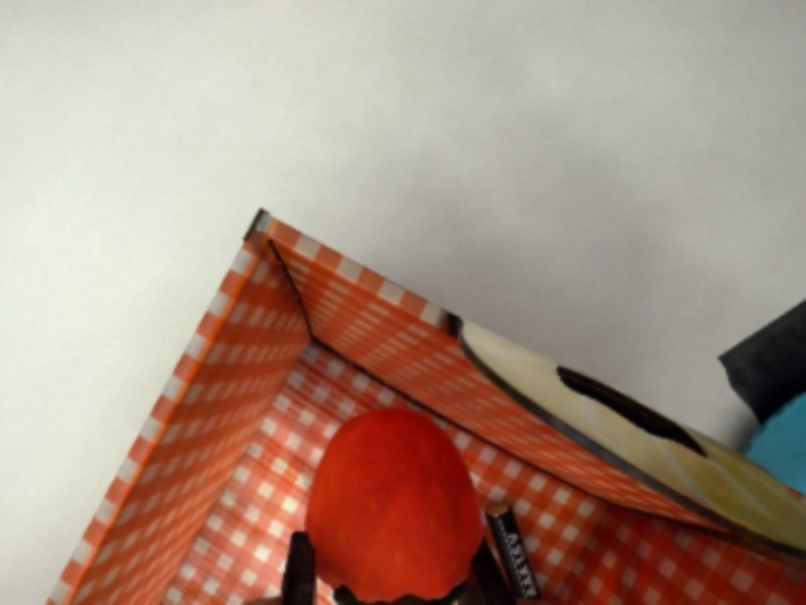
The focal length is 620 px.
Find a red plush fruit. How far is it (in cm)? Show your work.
Position in the image: (372, 545)
Edge pixels: (306, 506), (478, 506)
Span in the image = 478 - 306 = 172 px
Physical span ≈ 4.5 cm
Depth = focal length × physical span / span in the image = 620 × 4.5 / 172 = 16.2 cm
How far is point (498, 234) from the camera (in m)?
0.23
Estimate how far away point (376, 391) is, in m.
0.23
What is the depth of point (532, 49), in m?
0.23
